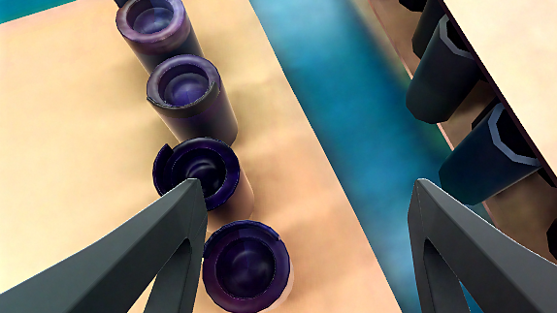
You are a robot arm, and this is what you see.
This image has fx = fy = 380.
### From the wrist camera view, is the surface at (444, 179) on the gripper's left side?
No

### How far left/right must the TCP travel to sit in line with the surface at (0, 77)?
16.8 cm to the left

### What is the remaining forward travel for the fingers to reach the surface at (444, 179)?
6.6 cm

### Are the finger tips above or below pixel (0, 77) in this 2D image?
Below

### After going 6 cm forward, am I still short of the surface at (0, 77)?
Yes

